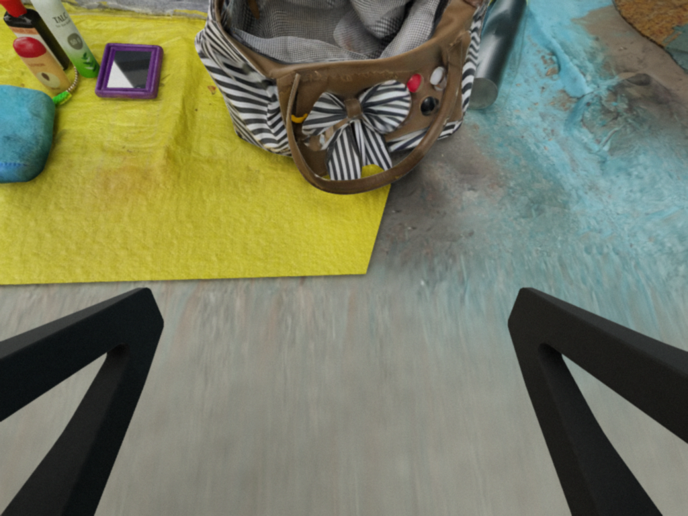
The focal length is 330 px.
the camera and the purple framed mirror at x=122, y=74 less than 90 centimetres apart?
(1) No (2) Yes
2
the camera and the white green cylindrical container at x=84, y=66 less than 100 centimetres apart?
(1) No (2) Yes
2
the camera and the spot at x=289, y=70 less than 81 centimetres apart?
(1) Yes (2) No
1
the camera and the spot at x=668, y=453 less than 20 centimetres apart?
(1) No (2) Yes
1
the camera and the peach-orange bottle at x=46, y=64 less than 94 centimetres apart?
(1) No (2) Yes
2
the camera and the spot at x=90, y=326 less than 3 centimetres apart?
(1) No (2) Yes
1
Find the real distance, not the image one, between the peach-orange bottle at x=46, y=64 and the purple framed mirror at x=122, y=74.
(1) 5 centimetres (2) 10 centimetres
2
